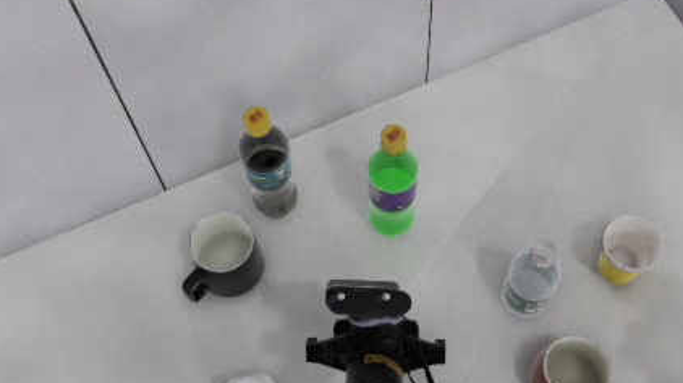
Q1. Jaw opening for the black mug at (235, 272)?
A1. 9.7 centimeters, roughly.

Q2. How much distance separates the camera from the red mug at (573, 366)?
A2. It's about 111.3 centimeters away.

Q3. How far is the green soda bottle at (400, 172) to the black mug at (235, 272)?
A3. It's about 24.6 centimeters.

Q4. How far is the gray drink bottle at (274, 178) from where the picture was taken?
A4. It's roughly 115.5 centimeters from the lens.

Q5. Checking: how far is the water bottle at (543, 267) from my camera right now?
A5. It's 107.0 centimeters away.

